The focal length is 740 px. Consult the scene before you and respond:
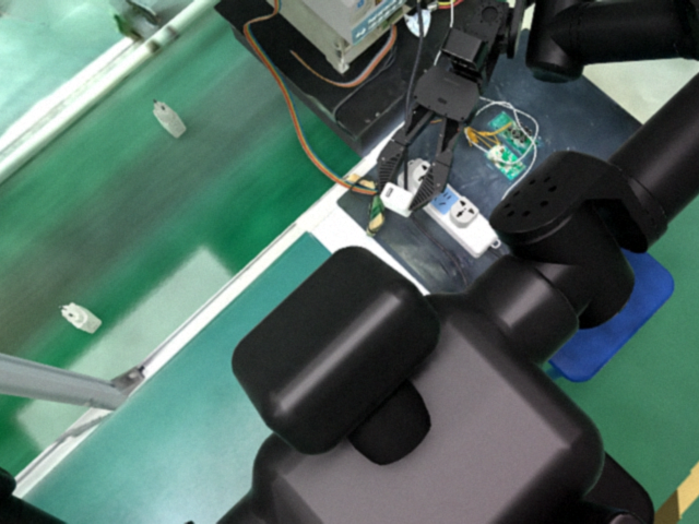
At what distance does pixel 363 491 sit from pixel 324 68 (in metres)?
0.742

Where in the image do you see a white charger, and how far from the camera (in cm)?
[397,194], 96.8 cm

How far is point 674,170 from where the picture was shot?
0.662m

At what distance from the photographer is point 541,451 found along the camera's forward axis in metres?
0.585

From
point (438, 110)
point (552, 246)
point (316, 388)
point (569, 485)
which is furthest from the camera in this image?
point (438, 110)

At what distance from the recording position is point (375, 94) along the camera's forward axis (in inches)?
44.69

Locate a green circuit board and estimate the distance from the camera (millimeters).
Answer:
(513, 135), 1187 millimeters

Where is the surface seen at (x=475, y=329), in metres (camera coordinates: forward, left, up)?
(0.627, -0.108, -0.057)

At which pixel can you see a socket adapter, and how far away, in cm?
(461,207), 110.3 cm

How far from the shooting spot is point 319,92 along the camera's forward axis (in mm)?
1142

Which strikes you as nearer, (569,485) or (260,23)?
(569,485)

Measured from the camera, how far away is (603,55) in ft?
2.898

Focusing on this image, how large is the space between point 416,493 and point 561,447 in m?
0.122

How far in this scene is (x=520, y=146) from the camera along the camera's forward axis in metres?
1.182

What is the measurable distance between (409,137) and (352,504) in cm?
53.5

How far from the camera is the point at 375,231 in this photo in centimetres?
115.0

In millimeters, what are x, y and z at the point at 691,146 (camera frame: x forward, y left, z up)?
(663, -311, 105)

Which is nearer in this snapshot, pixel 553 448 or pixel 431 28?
pixel 553 448

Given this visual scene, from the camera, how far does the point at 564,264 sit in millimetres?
651

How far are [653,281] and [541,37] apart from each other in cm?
68.2
